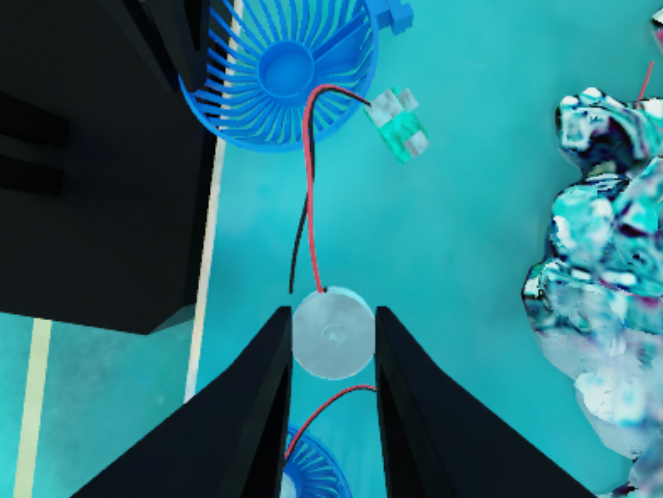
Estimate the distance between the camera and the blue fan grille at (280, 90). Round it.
20 centimeters
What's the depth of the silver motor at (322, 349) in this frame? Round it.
11 centimeters
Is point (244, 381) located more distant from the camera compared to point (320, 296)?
no
